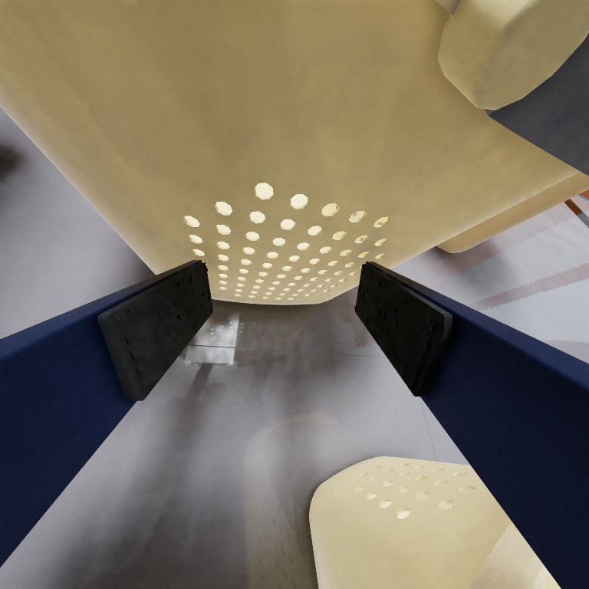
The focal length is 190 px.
Between point (79, 214) and point (172, 582), the one more in the foreground is point (172, 582).
The camera's distance to point (319, 246) comes out to 8.0 centimeters.
From the viewpoint of this photo, point (366, 511) is 8.9 centimeters away.
Point (244, 460) sits 13.1 centimeters from the camera.
The camera depth at point (551, 236) is 67.0 centimeters.
The camera's distance to point (51, 452) comes out to 3.1 centimeters.
